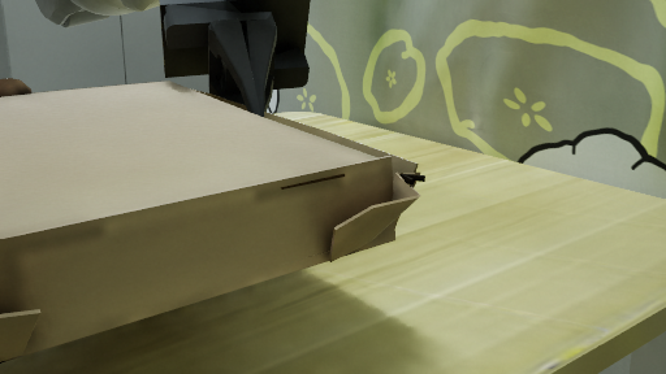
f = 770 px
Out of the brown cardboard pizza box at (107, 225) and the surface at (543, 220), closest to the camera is the brown cardboard pizza box at (107, 225).
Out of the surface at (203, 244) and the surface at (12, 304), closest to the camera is the surface at (12, 304).
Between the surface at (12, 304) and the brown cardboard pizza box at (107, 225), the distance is four centimetres.
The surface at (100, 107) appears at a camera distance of forty-six centimetres.
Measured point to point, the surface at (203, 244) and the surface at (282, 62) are twenty-six centimetres apart.
